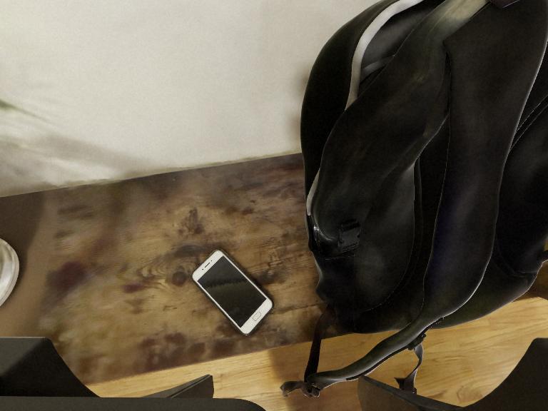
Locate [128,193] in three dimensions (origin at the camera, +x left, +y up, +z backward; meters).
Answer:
(0.288, 0.023, -0.529)

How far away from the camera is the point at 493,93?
0.176 metres

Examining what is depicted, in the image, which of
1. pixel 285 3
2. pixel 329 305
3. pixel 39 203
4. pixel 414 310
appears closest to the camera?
pixel 285 3

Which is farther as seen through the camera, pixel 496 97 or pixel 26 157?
pixel 26 157

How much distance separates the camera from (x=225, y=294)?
44.2 cm

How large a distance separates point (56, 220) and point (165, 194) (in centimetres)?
20.6

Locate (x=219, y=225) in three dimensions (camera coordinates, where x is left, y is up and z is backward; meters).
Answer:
(0.102, -0.037, -0.501)

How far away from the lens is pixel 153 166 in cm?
56.2

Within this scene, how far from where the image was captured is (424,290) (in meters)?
0.284

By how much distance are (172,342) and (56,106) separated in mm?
395

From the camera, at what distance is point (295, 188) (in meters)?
0.532

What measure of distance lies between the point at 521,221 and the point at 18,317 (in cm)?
77.7

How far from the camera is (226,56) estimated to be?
370 mm

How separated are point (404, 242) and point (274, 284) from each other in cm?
21.6

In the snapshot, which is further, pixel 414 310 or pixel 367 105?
pixel 414 310

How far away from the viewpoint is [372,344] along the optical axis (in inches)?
43.12

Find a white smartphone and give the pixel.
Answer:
[222, 280]

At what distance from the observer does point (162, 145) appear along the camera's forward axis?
1.671ft
